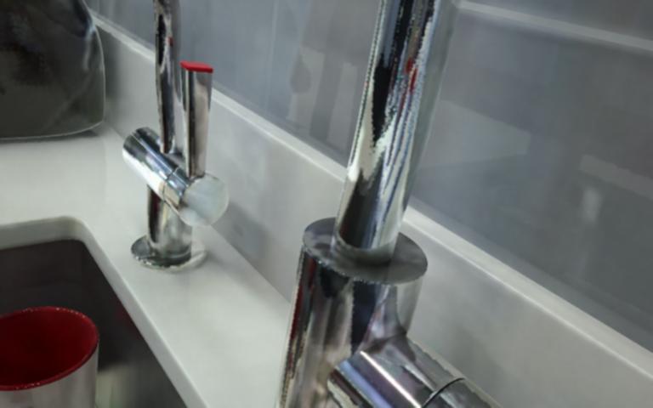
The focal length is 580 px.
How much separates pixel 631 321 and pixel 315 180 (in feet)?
0.608

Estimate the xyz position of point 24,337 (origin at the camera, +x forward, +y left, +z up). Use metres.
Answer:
(0.435, 0.228, -0.101)

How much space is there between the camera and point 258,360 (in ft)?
1.083

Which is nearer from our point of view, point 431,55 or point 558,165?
point 431,55

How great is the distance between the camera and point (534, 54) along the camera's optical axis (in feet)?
0.758

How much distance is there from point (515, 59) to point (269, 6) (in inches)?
7.80

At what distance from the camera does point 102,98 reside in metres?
0.616

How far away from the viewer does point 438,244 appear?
0.881 feet

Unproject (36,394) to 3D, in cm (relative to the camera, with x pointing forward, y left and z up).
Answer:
(36.7, 18.5, -12.2)

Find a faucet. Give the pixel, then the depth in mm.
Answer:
(395,129), 203 mm

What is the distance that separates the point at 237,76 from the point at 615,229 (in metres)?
0.295

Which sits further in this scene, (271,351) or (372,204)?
(271,351)

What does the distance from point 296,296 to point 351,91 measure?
0.447 ft

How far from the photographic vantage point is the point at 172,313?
359mm

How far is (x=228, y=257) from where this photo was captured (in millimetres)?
430

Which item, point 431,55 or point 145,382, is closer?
point 431,55

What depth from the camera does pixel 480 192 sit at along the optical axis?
10.31 inches

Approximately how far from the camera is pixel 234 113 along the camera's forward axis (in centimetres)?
41.3
